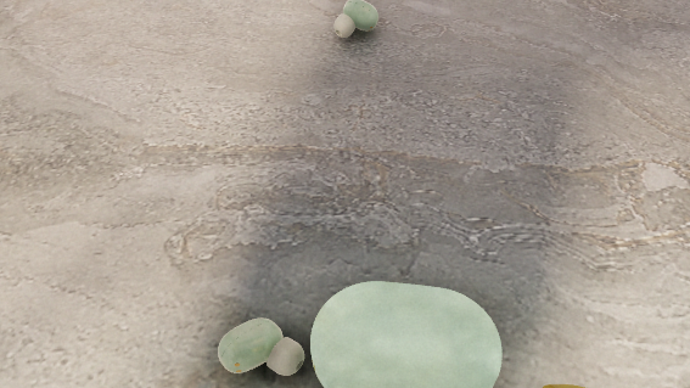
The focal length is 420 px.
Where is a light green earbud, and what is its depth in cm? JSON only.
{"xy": [239, 348], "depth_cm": 13.5}
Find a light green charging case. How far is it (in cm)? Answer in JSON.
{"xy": [422, 337], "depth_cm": 12.7}
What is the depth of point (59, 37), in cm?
25.2
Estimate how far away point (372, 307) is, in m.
0.132
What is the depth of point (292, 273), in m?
0.169
